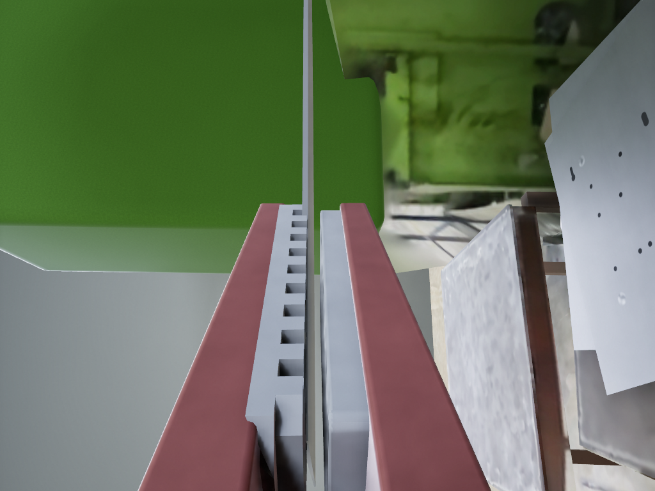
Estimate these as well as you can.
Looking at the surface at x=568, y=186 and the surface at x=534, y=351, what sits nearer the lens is the surface at x=568, y=186.
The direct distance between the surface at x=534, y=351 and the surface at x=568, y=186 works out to 24.4 centimeters.
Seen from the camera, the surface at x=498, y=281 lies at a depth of 73.8 centimeters.
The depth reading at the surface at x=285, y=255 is 5.5 centimeters.
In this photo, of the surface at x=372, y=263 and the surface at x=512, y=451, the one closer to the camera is the surface at x=372, y=263.
